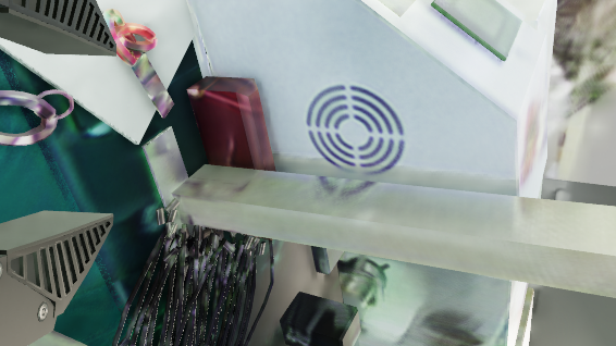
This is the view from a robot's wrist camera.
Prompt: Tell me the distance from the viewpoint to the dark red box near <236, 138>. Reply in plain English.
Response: Its depth is about 46.9 cm.

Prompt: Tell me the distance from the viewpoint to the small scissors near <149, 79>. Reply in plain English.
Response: Its depth is about 41.3 cm.

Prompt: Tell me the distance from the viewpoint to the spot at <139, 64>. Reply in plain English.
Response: Its depth is about 40.1 cm.

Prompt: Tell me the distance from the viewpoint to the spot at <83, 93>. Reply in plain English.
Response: Its depth is about 37.0 cm.

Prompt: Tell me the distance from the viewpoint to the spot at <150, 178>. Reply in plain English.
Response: Its depth is about 45.0 cm.

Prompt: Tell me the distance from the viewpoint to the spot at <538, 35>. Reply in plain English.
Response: Its depth is about 48.4 cm.

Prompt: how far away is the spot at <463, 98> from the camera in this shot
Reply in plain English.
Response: I'd estimate 38.6 cm.

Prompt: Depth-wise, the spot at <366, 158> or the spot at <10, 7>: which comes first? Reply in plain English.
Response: Looks like the spot at <10, 7>.

